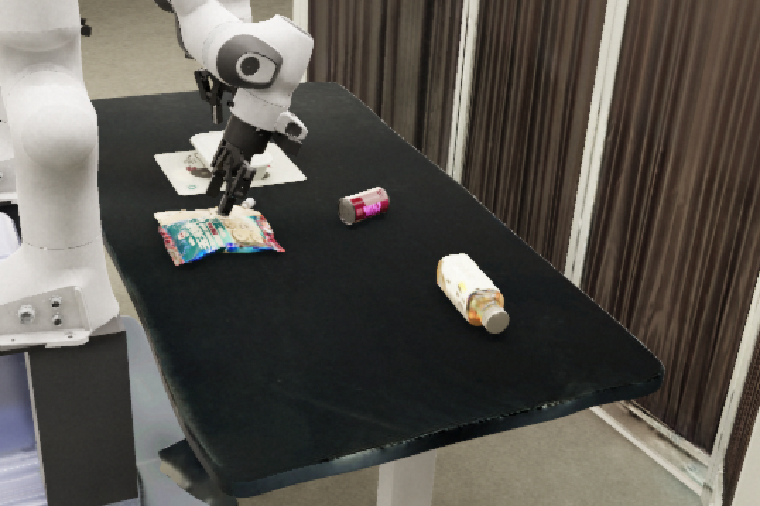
how wide the drink bottle near (461,283) is? Roughly 0.07 m
depth from camera for the drink can near (358,207) Roughly 1.91 m
